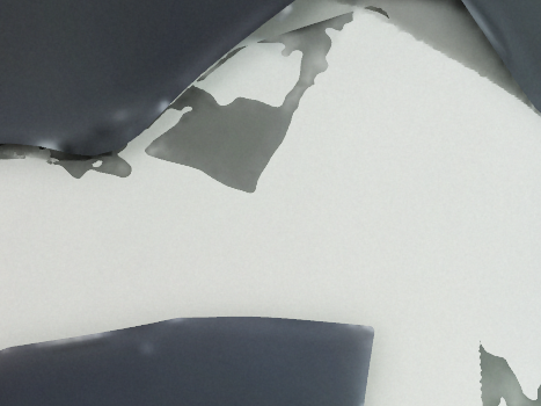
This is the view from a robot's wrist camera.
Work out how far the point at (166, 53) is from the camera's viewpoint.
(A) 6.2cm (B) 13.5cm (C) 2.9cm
B
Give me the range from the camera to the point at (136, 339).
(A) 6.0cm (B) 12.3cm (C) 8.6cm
B
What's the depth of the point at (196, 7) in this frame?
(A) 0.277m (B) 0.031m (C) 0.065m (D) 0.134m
D
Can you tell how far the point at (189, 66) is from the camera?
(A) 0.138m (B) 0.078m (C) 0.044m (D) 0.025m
A
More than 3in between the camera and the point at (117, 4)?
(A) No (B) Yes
B
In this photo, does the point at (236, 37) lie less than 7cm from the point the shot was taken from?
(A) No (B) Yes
A
